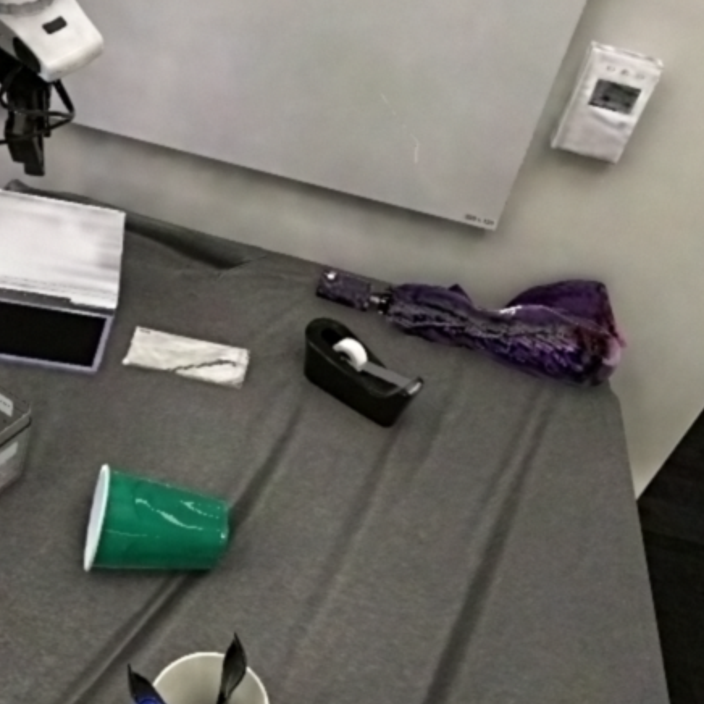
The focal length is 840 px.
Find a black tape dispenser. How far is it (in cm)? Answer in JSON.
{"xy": [383, 407], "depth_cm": 98.1}
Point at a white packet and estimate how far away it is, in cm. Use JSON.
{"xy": [226, 360], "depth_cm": 101.0}
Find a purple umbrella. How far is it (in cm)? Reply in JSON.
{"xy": [535, 331], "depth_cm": 108.7}
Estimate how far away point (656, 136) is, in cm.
101.2
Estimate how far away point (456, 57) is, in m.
0.959
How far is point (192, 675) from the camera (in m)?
0.642
